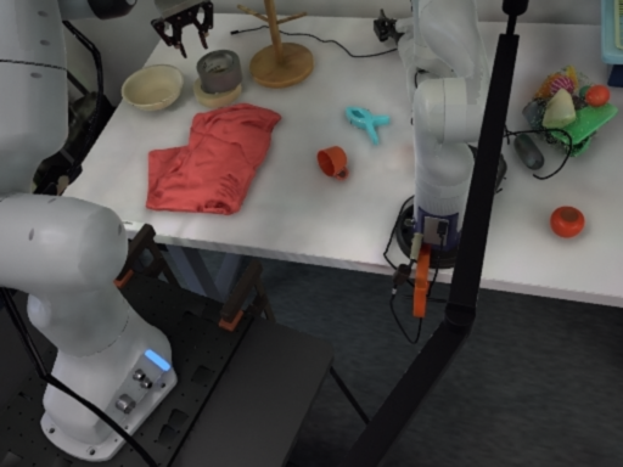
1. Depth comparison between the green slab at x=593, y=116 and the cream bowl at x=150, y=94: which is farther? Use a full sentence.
Comparing how far the green slab at x=593, y=116 and the cream bowl at x=150, y=94 are from the camera, the farther is the cream bowl.
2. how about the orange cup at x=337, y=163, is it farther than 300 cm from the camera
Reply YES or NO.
NO
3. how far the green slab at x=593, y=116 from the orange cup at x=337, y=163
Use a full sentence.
The green slab at x=593, y=116 and the orange cup at x=337, y=163 are 50.4 cm apart.
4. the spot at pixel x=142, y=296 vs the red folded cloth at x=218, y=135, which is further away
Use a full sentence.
Of the two, the spot at pixel x=142, y=296 and the red folded cloth at x=218, y=135, the farther is the red folded cloth at x=218, y=135.
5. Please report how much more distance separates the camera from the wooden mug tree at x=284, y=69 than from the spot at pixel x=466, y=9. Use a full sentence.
From the viewpoint, the wooden mug tree at x=284, y=69 is farther than the spot at pixel x=466, y=9 by approximately 52.0 cm.
